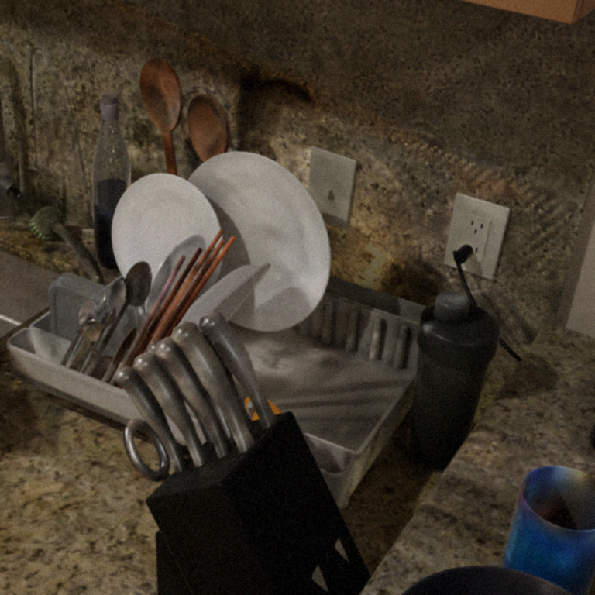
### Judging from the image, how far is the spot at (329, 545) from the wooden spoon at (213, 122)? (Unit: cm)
Close to 66cm.

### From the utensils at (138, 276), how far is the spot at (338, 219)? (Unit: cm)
They're about 38cm apart.

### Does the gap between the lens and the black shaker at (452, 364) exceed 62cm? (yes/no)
Yes.

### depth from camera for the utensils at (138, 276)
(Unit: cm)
About 116cm.

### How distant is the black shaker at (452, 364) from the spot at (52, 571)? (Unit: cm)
I'd say 50cm.

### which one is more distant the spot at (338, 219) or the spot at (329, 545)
That would be the spot at (338, 219).

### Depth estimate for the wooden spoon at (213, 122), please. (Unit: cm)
I'd estimate 139cm.

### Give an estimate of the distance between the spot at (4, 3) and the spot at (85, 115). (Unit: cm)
Just about 22cm.

